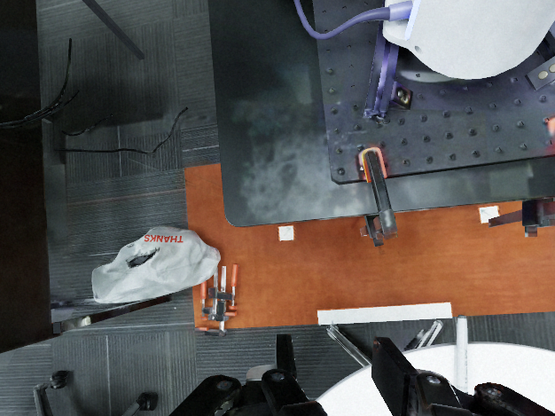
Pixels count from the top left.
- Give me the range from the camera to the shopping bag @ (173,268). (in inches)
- 39.7 inches
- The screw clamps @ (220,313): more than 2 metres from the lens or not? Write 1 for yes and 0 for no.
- 0
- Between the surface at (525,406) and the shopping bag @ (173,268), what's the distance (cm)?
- 100.4 centimetres
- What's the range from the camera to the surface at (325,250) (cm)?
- 113.4 centimetres
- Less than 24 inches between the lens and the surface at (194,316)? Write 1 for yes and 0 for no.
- 0
